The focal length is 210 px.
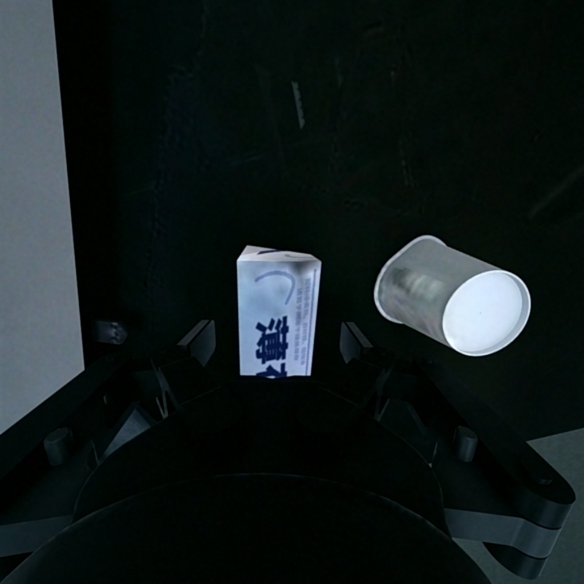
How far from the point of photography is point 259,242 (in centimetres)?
18.7

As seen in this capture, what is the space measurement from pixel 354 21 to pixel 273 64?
0.06 meters

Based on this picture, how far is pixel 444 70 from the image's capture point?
0.529 feet

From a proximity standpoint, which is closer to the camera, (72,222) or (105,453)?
(72,222)

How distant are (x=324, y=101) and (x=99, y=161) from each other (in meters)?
0.18

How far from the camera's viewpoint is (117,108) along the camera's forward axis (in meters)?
0.16

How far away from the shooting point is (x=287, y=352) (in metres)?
0.15

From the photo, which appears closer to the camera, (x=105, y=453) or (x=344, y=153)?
(x=344, y=153)

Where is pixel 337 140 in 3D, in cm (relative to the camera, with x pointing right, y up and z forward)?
(3.6, 12.0, 17.0)

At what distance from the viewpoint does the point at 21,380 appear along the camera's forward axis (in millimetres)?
120

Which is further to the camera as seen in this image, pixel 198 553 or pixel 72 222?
pixel 72 222

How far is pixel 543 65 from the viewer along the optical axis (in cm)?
16.3

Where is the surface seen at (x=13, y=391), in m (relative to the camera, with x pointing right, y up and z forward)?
(-0.151, -0.054, 0.117)

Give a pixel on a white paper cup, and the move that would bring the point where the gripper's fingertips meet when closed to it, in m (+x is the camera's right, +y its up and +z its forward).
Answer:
(469, 297), offset (0.120, 0.024, -0.018)

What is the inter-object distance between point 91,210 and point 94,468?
0.20 meters

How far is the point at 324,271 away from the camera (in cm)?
19.5

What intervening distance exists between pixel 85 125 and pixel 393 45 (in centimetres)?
23.6

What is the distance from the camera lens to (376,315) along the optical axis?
0.681 ft
